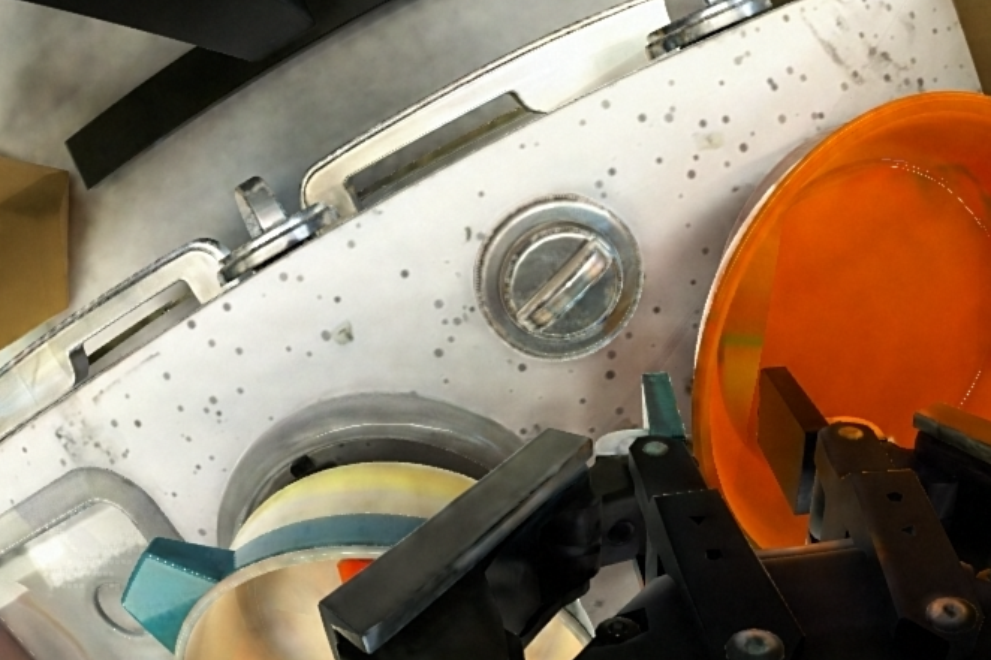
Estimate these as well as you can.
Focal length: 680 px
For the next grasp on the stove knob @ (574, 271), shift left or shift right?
Left

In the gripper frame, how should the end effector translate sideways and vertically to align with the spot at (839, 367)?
Right: 5.4 cm, down: 1.0 cm

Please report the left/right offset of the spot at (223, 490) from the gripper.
Left: 15.8 cm

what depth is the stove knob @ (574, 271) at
About 19.4 cm

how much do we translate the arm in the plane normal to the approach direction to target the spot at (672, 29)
Left: 0.0 cm, up: 10.2 cm

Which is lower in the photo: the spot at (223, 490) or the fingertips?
The spot at (223, 490)

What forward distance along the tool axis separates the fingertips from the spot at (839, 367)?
About 4.7 cm

